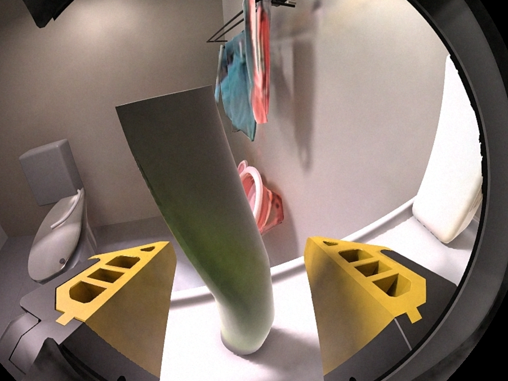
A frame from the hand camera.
Estimate depth: pixel (198,312).
13.5 cm

How much left-right adjustment before the fingers are lined up with pixel (198,312)?
Left: 3.0 cm

How far forward until the jaws are level with pixel (296,272)?
4.4 cm

